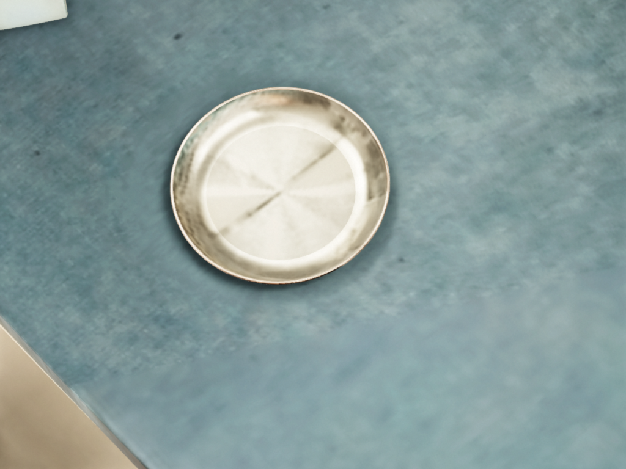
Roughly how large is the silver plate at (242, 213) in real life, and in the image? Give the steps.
Real span: about 13.8 cm
Edge pixels: (169, 185), (389, 185)
Apparent span = 389 - 169 = 220 px
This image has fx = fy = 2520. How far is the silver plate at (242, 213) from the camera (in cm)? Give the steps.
Distance = focal length * real span / apparent span = 2520 * 13.8 / 220 = 158.1 cm
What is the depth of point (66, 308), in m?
1.56
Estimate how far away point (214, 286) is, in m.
1.56
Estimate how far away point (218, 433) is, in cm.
151.9
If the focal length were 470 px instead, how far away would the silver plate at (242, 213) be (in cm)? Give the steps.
Distance = focal length * real span / apparent span = 470 * 13.8 / 220 = 29.5 cm
